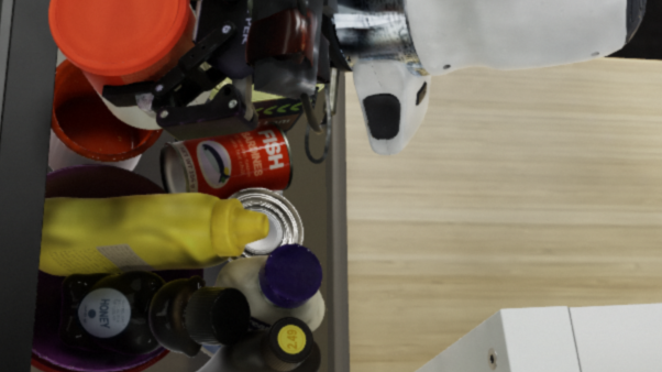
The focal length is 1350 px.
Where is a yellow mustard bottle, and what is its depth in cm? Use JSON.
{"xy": [98, 239], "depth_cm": 94.1}
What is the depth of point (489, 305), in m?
1.121
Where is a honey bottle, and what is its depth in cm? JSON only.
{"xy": [145, 301], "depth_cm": 94.2}
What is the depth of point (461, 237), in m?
1.141
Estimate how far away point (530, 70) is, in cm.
123.2
